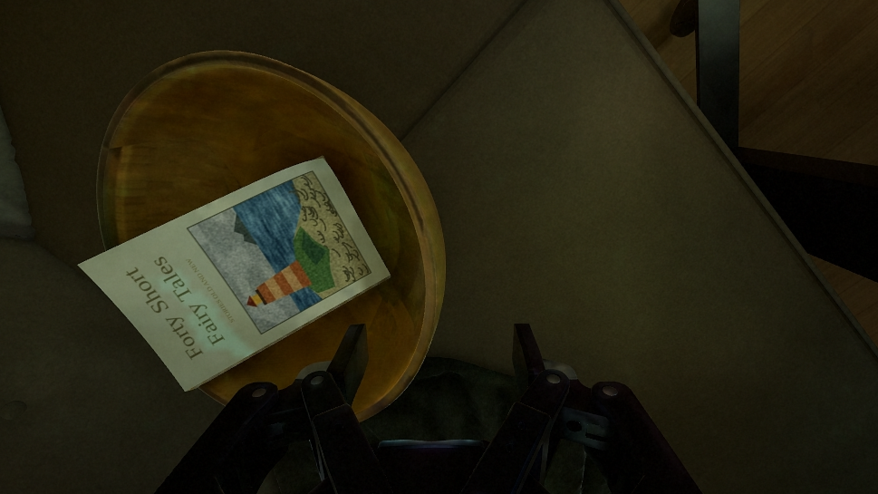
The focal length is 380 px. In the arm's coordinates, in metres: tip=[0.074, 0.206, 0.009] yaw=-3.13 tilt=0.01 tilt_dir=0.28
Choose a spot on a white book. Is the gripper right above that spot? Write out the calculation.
White book: at (167, 279)
Where the gripper would land: (444, 271)
Gap right in the picture ≈ -0.220 m
Gap up in the picture ≈ -0.020 m
Picture right, in the arm's axes = (cos(yaw), sin(yaw)) = (cos(-3.13), sin(-3.13)) = (-1.000, -0.012)
Picture up, in the arm's axes = (-sin(yaw), cos(yaw)) = (0.012, -1.000)
Move = gap right × picture right + gap up × picture up = -0.220 × (-1.000, -0.012) + (-0.020) × (0.012, -1.000) = (0.220, 0.023) m
New position = tip + move = (0.074, 0.206) + (0.220, 0.023) = (0.294, 0.229) m
Length of the move = √(0.220² + 0.023²) = 0.221 m
Lined up (within 0.02 m)? 0.221 ≥ 0.02, so no
